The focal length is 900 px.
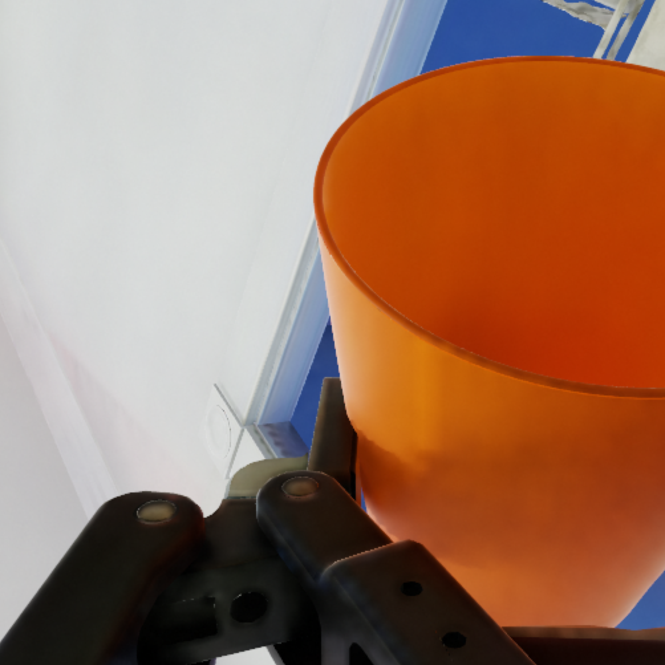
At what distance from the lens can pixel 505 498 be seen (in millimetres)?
116

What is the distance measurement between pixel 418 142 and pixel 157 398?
1837 mm

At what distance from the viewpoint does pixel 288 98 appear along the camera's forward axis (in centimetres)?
144.2

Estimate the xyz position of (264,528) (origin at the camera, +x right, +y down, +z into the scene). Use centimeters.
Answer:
(-0.9, 2.6, 11.6)

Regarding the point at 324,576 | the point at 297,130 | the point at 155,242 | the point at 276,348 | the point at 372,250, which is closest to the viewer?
the point at 324,576

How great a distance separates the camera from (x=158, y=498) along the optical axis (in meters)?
0.117

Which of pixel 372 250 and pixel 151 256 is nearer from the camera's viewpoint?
pixel 372 250

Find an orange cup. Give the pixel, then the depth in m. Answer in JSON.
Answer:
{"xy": [527, 215], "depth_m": 0.167}

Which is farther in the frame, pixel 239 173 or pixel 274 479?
pixel 239 173

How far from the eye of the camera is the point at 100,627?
94 mm

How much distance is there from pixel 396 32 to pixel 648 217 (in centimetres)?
113.2

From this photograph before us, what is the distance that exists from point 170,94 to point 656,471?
1797 mm

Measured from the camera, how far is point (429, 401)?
0.361 ft

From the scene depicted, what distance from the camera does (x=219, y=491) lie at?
1717 mm

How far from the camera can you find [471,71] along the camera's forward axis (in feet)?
0.486

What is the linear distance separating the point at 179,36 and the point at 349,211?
1.726m

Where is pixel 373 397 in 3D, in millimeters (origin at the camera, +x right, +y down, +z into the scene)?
(6, 9, 122)

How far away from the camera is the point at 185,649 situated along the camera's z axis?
4.55 inches
